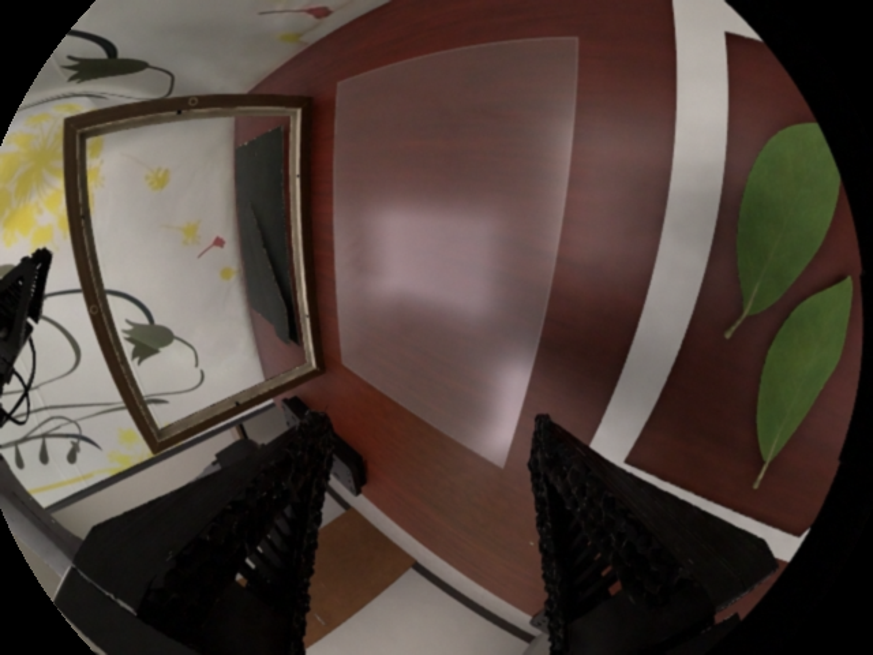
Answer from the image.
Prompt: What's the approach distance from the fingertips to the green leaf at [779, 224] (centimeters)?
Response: 1.6 centimeters

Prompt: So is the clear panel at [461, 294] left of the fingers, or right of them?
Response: right

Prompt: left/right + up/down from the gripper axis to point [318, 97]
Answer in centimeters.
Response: left: 11.1 centimeters, then up: 15.8 centimeters

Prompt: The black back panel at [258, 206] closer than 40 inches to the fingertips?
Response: yes

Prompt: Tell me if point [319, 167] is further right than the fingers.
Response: no

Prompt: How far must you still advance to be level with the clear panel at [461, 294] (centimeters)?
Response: 12.0 centimeters

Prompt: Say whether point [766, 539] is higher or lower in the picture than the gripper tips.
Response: lower

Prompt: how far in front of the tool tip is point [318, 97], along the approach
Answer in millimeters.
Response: 241 millimeters

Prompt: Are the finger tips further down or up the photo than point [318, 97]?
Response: down

